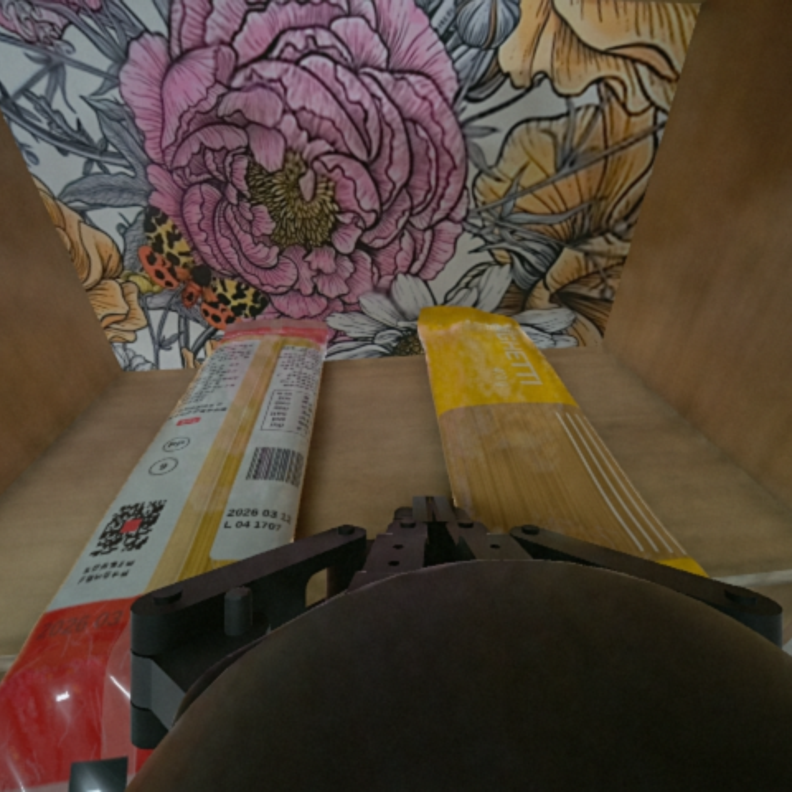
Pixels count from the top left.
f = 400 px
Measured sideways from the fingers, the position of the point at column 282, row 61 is 12 cm to the left.
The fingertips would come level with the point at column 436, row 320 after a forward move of 17 cm.
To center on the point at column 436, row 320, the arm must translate right.
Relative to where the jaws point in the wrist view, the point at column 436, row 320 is 11 cm up.
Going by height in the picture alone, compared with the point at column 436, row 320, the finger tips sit lower.
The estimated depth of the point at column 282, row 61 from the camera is 35 cm.
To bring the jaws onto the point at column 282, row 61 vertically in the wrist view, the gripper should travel 34 cm up.
